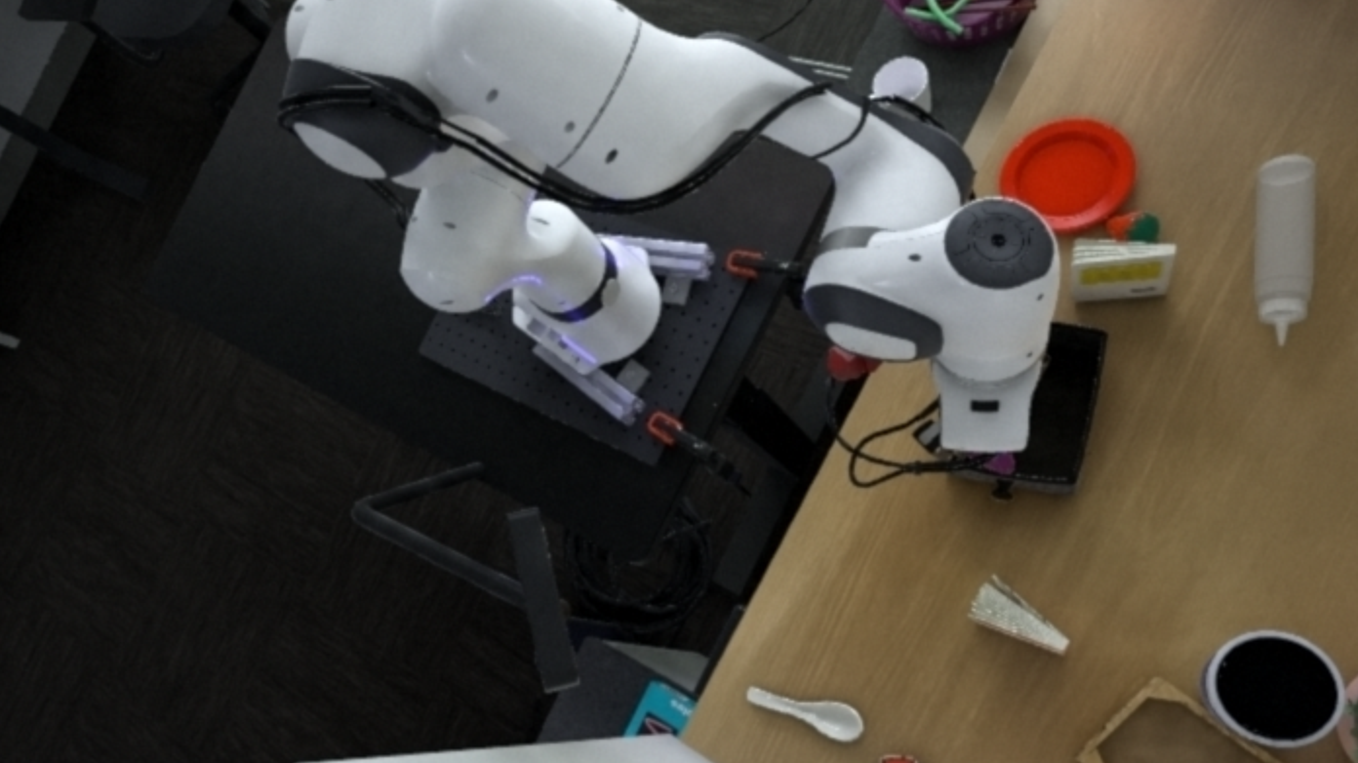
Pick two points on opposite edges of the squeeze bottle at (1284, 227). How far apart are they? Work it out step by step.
Real size ≈ 14.7 cm
Opposite edges: (1284, 156), (1284, 298)
Size in pixels = 298 − 156 = 142 px
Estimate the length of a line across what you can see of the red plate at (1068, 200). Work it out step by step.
Real size ≈ 13.6 cm
Opposite edges: (1022, 138), (1120, 204)
Size in pixels = √((1120 − 1022)² + (204 − 138)²) = 118 px
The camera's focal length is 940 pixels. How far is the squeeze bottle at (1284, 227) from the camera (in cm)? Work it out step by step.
Distance = focal length × real size / size in pixels = 940 × 14.7 / 142 = 97.3 cm
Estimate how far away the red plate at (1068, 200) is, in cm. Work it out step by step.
Distance = focal length × real size / size in pixels = 940 × 13.6 / 118 = 108.3 cm
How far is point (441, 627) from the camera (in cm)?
221.4
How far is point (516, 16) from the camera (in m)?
0.561
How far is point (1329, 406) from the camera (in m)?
0.916
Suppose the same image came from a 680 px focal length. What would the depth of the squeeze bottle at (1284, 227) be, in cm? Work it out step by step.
Distance = focal length × real size / size in pixels = 680 × 14.7 / 142 = 70.4 cm
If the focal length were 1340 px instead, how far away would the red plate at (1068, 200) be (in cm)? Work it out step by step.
Distance = focal length × real size / size in pixels = 1340 × 13.6 / 118 = 154.4 cm
